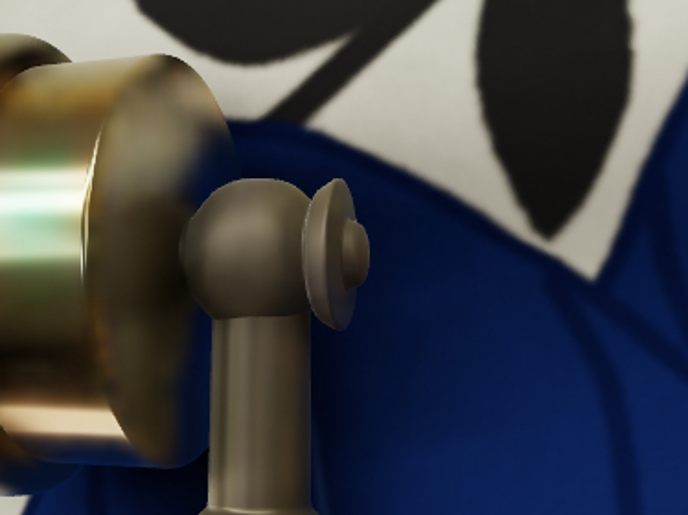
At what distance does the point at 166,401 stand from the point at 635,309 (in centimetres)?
6.0

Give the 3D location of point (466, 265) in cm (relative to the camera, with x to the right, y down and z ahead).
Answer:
(1.6, 0.1, 20.3)

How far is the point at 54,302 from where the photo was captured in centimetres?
16.5

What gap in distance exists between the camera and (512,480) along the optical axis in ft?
0.632

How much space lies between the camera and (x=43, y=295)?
0.166 meters

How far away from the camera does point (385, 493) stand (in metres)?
0.195

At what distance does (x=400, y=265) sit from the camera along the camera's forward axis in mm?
206

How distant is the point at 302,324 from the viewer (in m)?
0.183

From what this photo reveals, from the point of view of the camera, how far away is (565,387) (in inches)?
7.73

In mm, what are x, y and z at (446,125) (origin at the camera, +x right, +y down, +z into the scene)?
(13, -17, 200)

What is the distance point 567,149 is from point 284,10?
0.044 metres

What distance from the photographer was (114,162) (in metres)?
0.170

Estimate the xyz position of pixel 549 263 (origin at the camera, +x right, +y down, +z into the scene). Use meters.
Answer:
(0.026, 0.001, 0.199)

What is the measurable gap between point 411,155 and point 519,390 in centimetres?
3.4

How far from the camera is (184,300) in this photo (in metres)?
0.185
